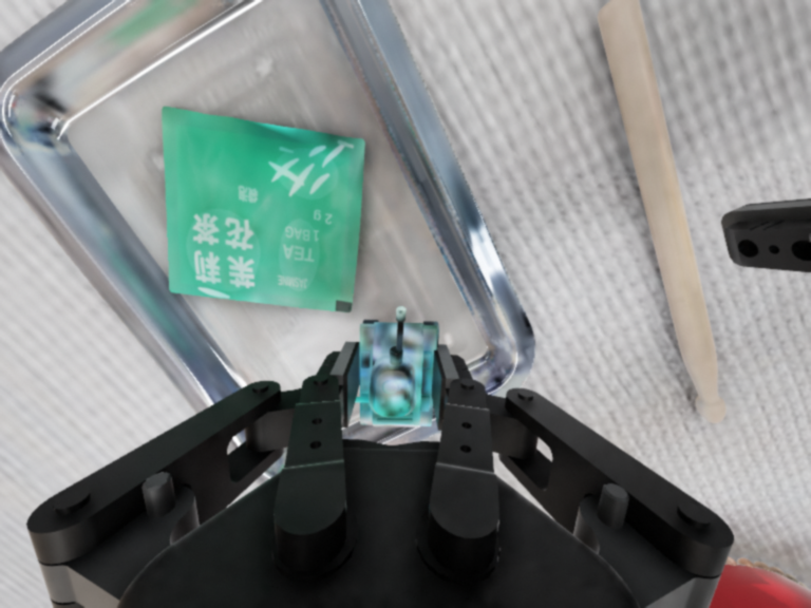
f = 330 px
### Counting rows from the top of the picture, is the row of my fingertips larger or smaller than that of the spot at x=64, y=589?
smaller

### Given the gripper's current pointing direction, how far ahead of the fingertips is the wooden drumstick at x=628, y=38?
2.9 cm

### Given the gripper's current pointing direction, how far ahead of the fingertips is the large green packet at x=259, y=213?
3.5 cm

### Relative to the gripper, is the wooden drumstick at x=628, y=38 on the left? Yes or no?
no

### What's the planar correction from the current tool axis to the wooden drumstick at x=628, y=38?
right by 10.4 cm, then up by 14.4 cm

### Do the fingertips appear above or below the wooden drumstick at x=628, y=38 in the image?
below

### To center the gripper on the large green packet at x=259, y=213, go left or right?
left

